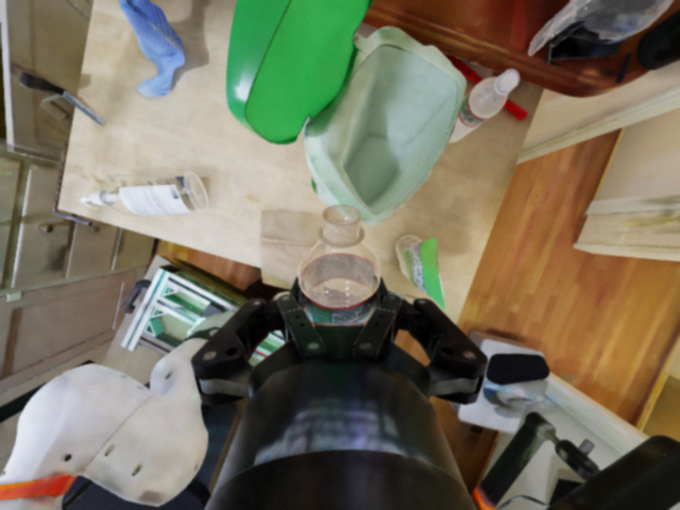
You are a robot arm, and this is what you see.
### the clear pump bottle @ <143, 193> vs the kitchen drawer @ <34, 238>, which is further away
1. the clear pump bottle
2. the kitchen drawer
2

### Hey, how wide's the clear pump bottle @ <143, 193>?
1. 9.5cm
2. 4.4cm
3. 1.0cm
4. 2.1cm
1

